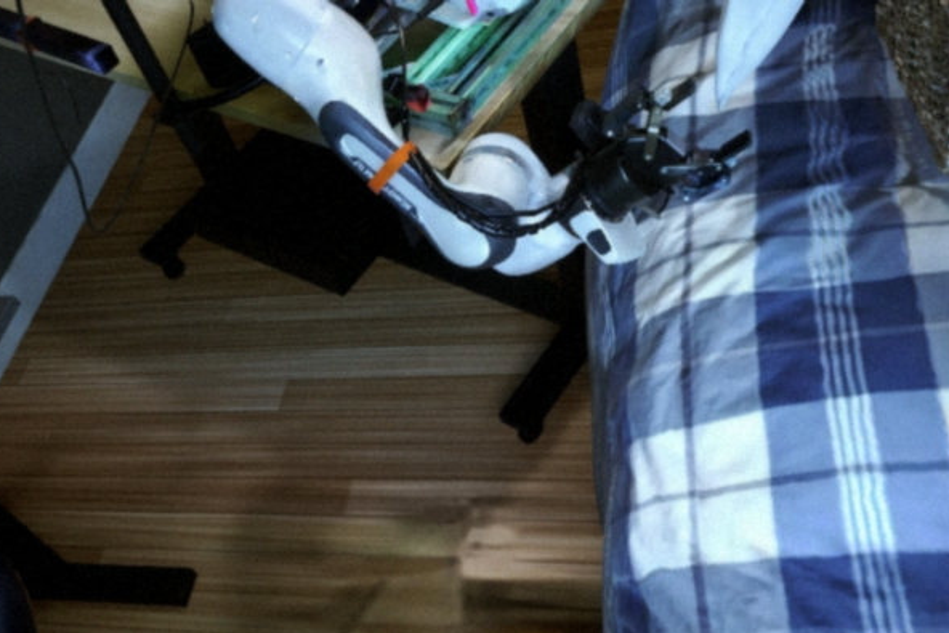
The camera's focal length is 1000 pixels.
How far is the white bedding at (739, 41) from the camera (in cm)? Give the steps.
Physical size ≈ 5.9 cm
Edge pixels: (718, 26), (763, 59)
Size in pixels = √((763 - 718)² + (59 - 26)²) = 56 px
Distance from the camera = focal length × physical size / size in pixels = 1000 × 5.9 / 56 = 105.4 cm
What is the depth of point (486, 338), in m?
2.096
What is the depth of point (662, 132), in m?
1.069
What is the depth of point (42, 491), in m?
2.144
